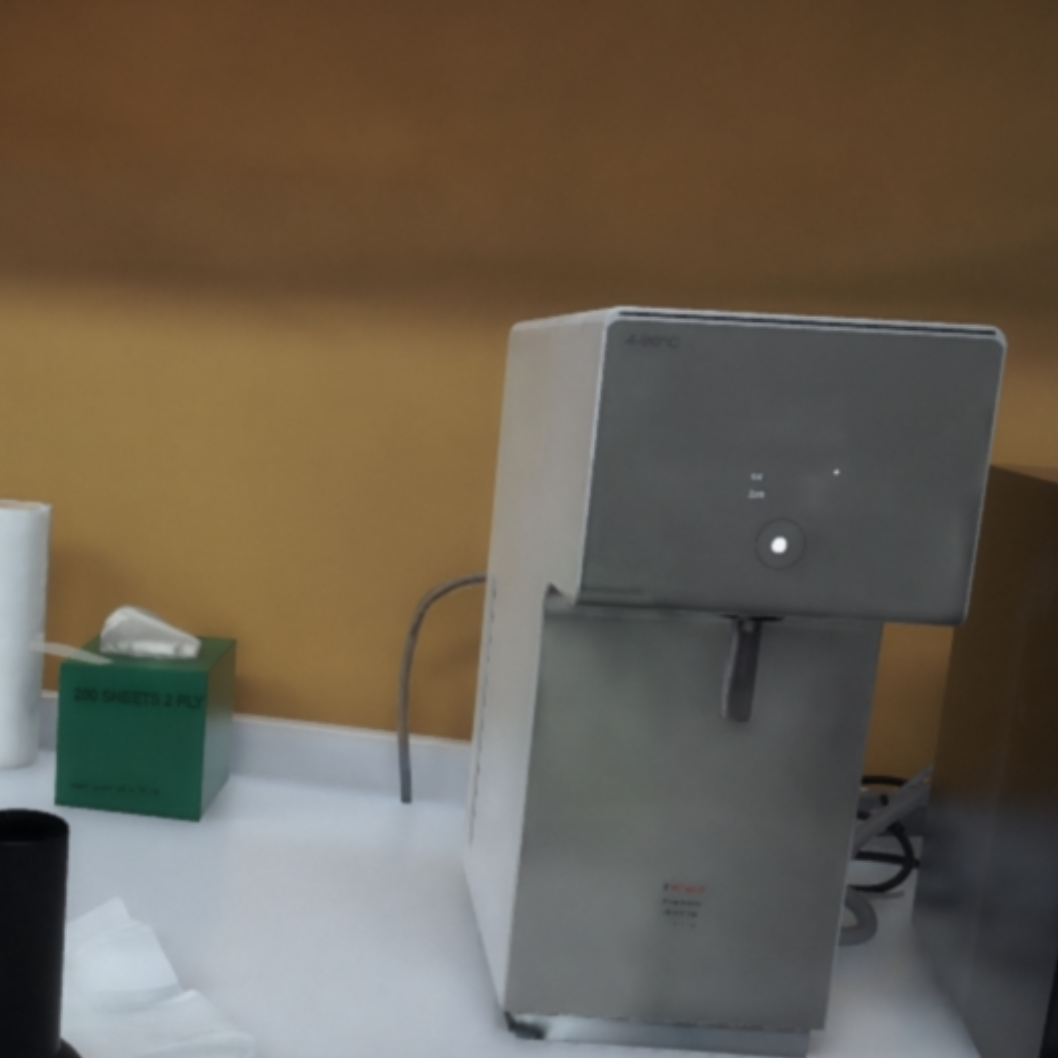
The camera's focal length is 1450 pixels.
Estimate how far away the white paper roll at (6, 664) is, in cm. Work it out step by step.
Physical size: about 22.1 cm
Opposite edges: (1, 769), (15, 499)
Apparent size = sqrt((15 - 1)^2 + (769 - 499)^2) = 270 px
Depth = focal length * physical size / apparent size = 1450 * 22.1 / 270 = 118.7 cm
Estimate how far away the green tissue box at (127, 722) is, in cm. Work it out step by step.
Physical size: about 15.7 cm
Opposite edges: (122, 813), (134, 607)
Apparent size = sqrt((134 - 122)^2 + (813 - 607)^2) = 206 px
Depth = focal length * physical size / apparent size = 1450 * 15.7 / 206 = 110.5 cm
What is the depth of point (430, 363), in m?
1.151
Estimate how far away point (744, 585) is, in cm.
64.4
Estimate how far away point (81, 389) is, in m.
1.211
